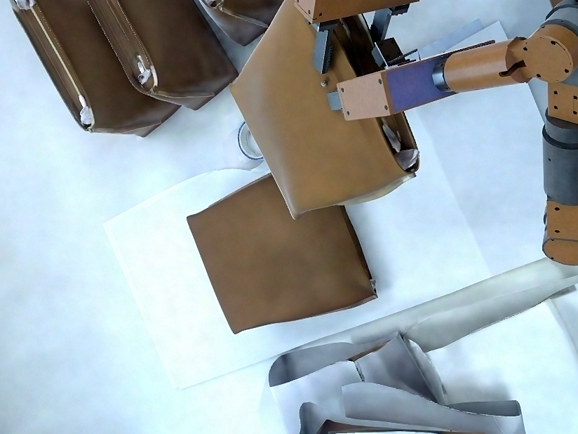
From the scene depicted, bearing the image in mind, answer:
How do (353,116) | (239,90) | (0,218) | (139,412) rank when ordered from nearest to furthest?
1. (353,116)
2. (239,90)
3. (139,412)
4. (0,218)

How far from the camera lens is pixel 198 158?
1243 millimetres

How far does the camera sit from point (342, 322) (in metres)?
1.157

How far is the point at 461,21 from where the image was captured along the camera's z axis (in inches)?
39.84

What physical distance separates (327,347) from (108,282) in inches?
23.28

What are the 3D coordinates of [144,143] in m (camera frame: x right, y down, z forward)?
(-0.351, -0.178, 1.290)

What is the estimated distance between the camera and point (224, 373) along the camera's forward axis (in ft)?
4.209

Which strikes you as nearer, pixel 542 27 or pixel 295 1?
pixel 542 27

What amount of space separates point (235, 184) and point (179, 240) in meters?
0.203

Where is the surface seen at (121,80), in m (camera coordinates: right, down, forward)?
(-0.333, -0.272, 1.059)

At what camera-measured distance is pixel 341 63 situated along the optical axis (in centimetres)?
67.2

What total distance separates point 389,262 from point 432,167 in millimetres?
213

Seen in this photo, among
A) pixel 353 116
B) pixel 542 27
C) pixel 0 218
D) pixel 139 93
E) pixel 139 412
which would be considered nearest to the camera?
pixel 542 27

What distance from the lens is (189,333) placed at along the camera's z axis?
1.297 meters

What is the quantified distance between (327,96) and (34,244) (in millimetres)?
1080

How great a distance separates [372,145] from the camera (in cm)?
67.3

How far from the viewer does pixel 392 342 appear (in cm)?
105.4

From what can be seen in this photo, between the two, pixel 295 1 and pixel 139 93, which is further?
pixel 139 93

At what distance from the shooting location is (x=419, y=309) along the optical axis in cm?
110.3

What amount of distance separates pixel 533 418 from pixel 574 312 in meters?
0.196

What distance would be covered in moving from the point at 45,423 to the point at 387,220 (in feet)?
3.673

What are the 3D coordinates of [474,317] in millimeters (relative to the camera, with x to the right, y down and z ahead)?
(367, 199, 1066)

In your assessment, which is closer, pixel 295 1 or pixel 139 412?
pixel 295 1
